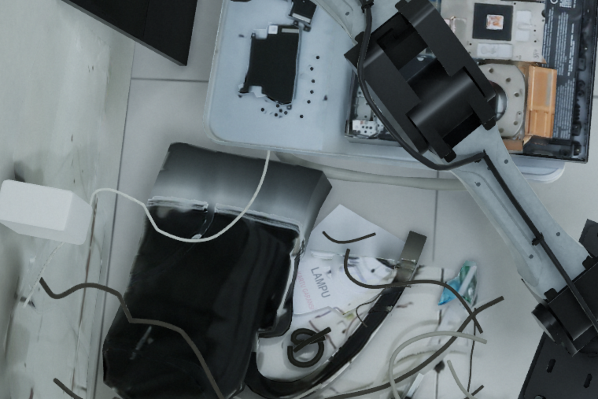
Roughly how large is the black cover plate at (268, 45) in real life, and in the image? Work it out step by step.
Actual size ≈ 8.7 cm
Edge pixels: (264, 96), (282, 24)
Size in the image = √((282 - 264)² + (96 - 24)²) = 74 px
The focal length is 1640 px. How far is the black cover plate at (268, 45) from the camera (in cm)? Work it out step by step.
Depth = focal length × actual size / size in the image = 1640 × 8.7 / 74 = 192.8 cm
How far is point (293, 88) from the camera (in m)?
1.86
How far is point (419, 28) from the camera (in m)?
1.48
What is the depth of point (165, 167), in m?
2.02
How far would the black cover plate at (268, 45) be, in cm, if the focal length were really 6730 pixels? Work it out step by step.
Depth = focal length × actual size / size in the image = 6730 × 8.7 / 74 = 791.2 cm
